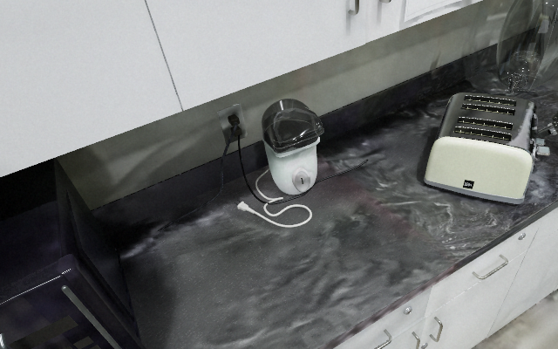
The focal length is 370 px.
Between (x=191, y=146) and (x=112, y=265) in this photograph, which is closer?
(x=112, y=265)

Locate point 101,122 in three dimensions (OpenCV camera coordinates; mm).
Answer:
(-285, -83, 601)

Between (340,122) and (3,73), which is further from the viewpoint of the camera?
(340,122)

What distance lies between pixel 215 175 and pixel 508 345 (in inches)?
53.09

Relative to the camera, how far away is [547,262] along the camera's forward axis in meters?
1.285

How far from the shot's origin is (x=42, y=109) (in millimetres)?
550

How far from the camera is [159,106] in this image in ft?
2.073

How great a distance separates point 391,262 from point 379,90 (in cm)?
65.9

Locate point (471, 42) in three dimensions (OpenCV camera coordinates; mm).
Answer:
(724, -497, 1408)

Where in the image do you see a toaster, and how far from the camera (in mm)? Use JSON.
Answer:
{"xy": [476, 132], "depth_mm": 971}

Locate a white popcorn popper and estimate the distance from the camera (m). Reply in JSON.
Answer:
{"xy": [291, 175], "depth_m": 1.051}

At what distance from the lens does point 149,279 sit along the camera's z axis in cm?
95.7

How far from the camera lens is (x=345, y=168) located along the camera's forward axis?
1185mm

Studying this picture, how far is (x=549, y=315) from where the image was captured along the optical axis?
5.137 ft

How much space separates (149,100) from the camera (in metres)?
0.619

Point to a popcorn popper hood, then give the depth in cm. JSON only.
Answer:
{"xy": [281, 131], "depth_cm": 95.3}

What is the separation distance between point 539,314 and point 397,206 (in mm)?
1063

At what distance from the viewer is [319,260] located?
93.3 cm

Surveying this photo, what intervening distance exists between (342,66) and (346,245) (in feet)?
1.865

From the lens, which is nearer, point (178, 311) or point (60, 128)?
point (60, 128)
